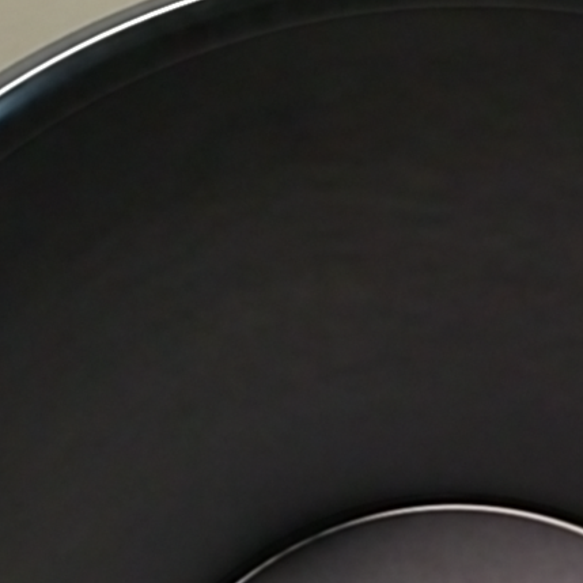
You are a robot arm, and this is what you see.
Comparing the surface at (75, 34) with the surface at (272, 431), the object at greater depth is the surface at (272, 431).
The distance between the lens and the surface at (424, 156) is 9.7 cm.
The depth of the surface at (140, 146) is 8.7 cm.
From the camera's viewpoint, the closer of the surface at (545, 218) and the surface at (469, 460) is the surface at (545, 218).
